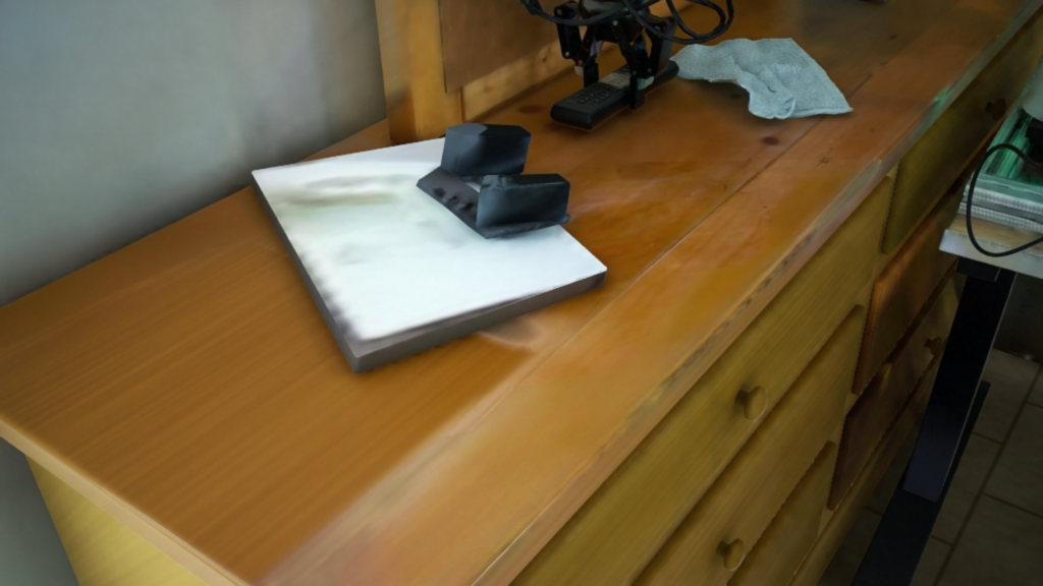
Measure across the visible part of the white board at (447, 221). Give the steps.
Real size ≈ 23.6 cm
Endpoints: (299, 274), (566, 179)
Apparent size = √((566 − 299)² + (274 − 179)²) = 283 px
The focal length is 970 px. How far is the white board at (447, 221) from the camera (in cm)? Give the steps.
Depth = focal length × real size ÷ apparent size = 970 × 23.6 ÷ 283 = 80.9 cm
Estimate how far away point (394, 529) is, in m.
0.580
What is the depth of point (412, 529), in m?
0.579
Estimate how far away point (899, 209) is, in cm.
119.2
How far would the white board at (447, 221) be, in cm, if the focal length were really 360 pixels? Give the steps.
Depth = focal length × real size ÷ apparent size = 360 × 23.6 ÷ 283 = 30.0 cm
